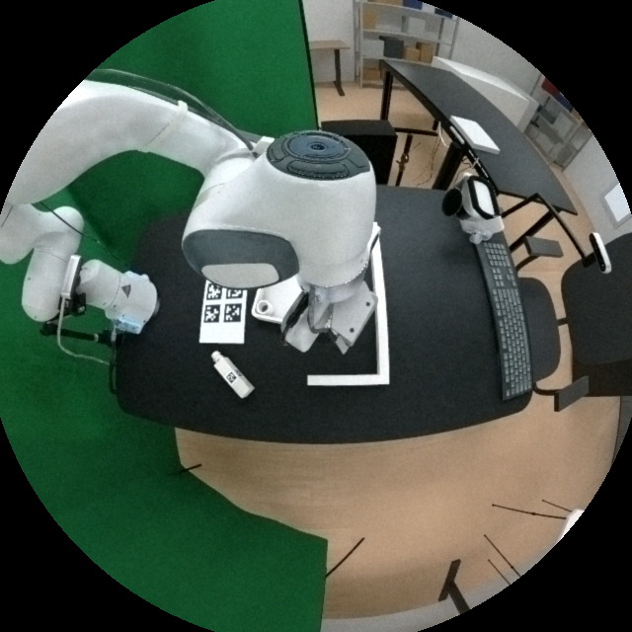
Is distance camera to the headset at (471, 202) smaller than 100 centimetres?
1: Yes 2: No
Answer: 1
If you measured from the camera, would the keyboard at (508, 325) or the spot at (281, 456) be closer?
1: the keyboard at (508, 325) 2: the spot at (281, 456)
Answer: 1
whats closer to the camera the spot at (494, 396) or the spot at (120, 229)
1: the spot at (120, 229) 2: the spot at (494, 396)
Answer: 2
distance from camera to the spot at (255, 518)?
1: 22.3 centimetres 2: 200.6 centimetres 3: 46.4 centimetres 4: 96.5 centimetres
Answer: 4
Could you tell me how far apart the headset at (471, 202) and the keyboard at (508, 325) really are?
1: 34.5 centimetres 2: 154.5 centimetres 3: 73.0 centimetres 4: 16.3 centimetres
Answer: 1
